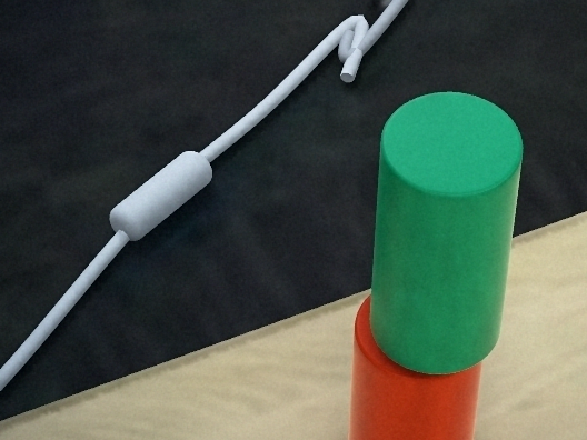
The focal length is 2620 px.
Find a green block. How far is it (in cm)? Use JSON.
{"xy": [440, 165], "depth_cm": 53.5}
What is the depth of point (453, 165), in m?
0.54
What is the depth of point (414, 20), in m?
1.96
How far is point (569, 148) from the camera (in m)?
1.89
